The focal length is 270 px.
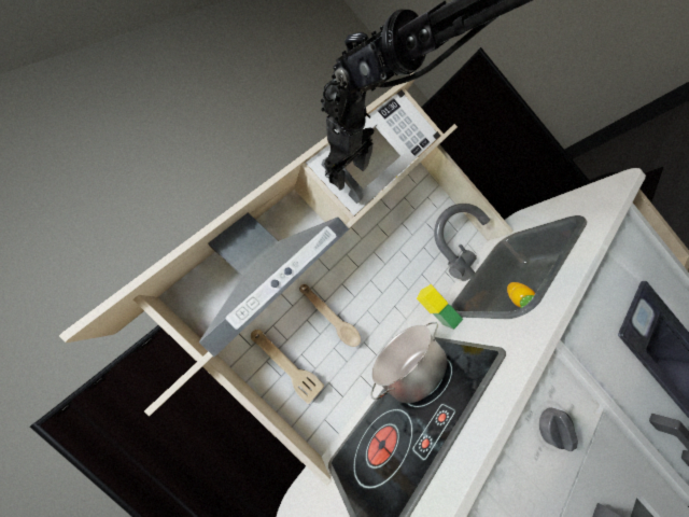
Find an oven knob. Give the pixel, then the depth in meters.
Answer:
(552, 423), 0.302 meters

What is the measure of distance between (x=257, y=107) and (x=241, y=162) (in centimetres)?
46.6

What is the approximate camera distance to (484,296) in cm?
55.5

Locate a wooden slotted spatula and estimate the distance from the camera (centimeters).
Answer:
(297,376), 47.0 centimeters

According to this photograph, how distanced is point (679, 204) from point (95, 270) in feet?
8.70

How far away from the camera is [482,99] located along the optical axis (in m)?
1.56

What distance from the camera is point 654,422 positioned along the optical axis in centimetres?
36.1

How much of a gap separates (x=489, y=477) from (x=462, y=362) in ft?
0.46

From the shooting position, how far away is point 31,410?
4.016 feet

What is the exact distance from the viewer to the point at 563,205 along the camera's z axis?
1.779 ft

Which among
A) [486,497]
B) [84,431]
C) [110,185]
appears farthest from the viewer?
[110,185]

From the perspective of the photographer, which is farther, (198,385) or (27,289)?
(27,289)

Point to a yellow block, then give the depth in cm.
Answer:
(434, 306), 48.6 cm

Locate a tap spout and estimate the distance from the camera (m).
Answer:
(439, 228), 0.585 m

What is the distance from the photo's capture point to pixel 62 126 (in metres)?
1.51

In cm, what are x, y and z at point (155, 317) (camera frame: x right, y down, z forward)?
(-26.5, 8.2, 38.1)

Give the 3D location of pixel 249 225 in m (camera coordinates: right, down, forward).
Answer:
(-0.157, -0.054, 0.446)

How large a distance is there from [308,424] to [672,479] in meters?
0.50

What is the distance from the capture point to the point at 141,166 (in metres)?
1.60

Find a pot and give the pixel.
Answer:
(399, 359)

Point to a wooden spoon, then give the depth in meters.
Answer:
(353, 335), 0.512 meters

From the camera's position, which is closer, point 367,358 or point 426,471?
point 426,471

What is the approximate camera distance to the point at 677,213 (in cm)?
103.5
